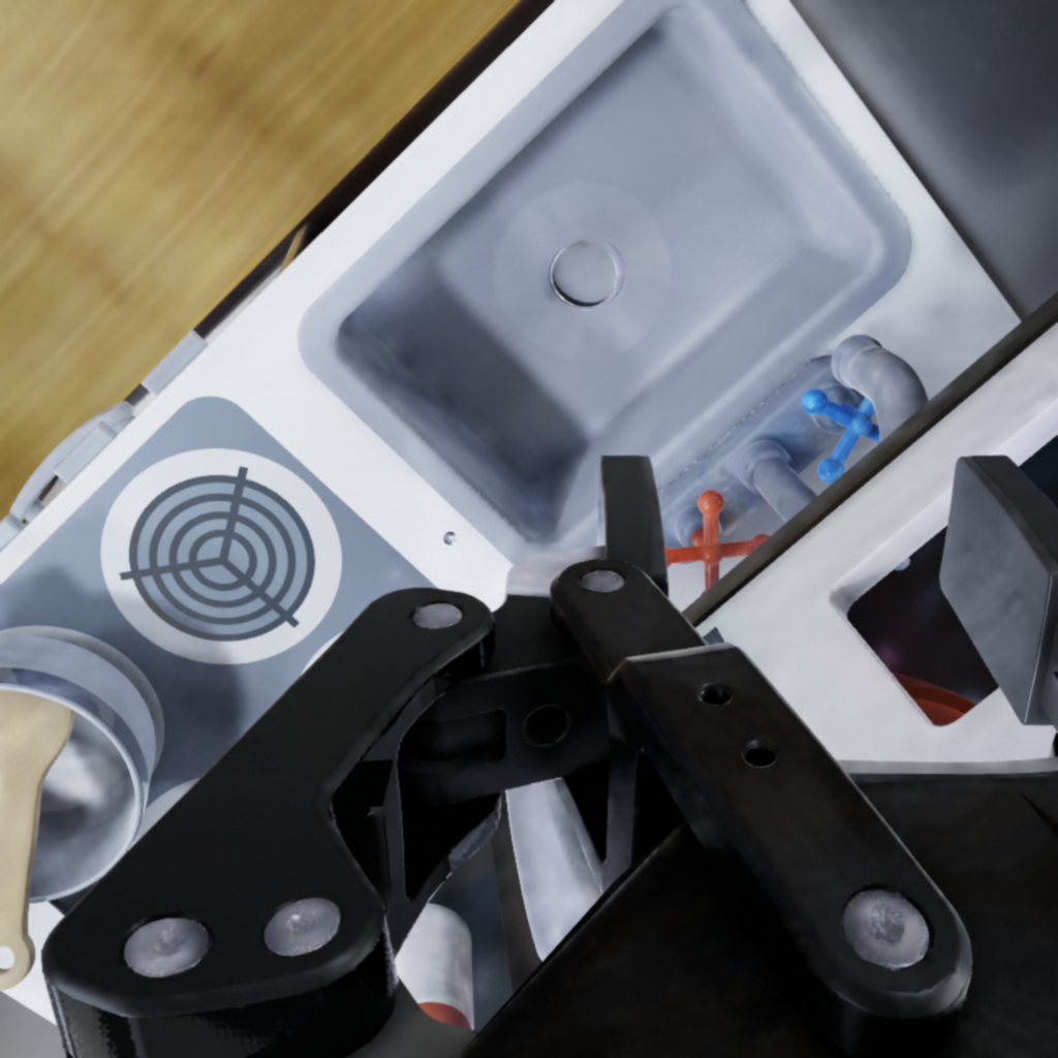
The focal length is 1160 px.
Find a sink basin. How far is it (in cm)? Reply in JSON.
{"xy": [623, 278], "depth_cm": 62.0}
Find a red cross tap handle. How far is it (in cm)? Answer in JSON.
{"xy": [707, 541], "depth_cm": 54.5}
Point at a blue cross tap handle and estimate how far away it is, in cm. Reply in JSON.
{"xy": [852, 421], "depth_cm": 52.9}
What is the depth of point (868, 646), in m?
0.328
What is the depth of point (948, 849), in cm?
8.9
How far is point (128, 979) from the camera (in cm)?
7.7
